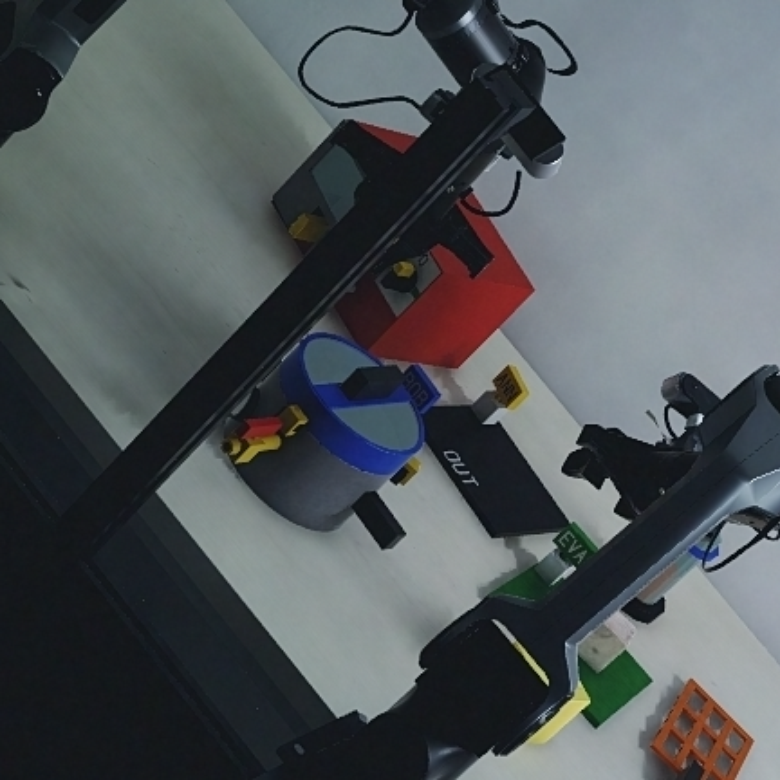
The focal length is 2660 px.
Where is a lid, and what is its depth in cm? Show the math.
Pixel: (336, 381)
Endpoints: (280, 370), (424, 437)
Span in the image = sqrt((424 - 280)**2 + (437 - 370)**2) = 159 px
Real span ~ 13.5 cm
Distance from the camera = focal length * real span / span in the image = 2660 * 13.5 / 159 = 225.8 cm
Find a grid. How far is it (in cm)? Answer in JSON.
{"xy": [688, 773], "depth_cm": 231.6}
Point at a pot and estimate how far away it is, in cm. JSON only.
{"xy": [253, 441], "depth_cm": 211.6}
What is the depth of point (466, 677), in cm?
189.9
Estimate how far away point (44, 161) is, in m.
2.300
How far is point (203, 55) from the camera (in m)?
2.665
